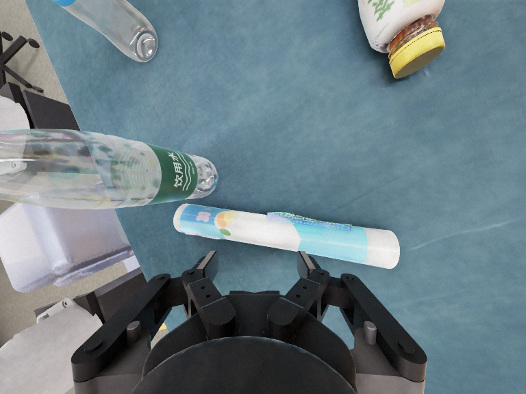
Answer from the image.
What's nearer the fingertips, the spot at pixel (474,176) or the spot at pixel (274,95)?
spot at pixel (274,95)
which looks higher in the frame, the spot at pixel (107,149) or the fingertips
the spot at pixel (107,149)
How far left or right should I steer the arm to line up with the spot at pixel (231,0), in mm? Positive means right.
-42
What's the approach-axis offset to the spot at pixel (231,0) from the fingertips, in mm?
103
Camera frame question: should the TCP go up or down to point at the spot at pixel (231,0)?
up
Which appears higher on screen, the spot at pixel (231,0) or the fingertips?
the spot at pixel (231,0)
